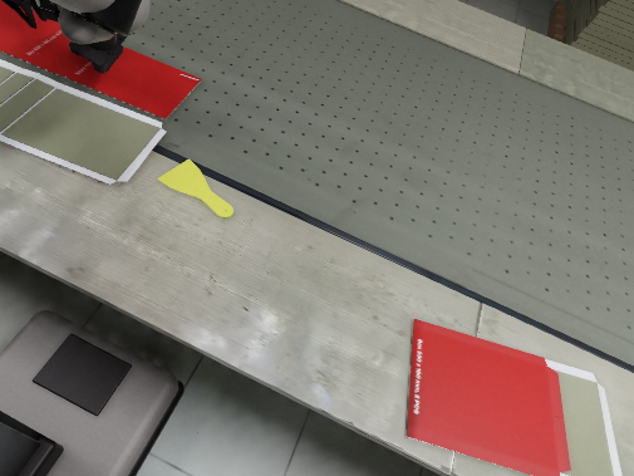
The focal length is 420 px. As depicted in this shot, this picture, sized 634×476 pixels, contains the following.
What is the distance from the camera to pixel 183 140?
82.4 cm

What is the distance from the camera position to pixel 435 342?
69.9 centimetres

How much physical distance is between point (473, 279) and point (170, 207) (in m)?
0.57

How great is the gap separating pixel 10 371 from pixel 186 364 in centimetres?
49.4

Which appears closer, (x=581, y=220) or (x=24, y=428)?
(x=24, y=428)

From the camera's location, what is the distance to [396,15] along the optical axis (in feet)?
4.31

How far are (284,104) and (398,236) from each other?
406 millimetres

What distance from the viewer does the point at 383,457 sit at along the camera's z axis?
1.35 m

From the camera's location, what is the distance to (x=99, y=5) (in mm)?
360

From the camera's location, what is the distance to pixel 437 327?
0.72 m

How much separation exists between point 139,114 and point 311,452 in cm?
109.2

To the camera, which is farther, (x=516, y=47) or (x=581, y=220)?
(x=516, y=47)

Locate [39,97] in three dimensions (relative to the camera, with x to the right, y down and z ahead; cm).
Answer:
(-54.7, -27.7, 78.9)

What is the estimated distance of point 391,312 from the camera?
718mm

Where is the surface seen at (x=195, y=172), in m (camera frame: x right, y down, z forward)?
(-0.231, -0.123, 0.777)

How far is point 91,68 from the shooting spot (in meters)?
0.87

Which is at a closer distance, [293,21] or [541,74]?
[293,21]
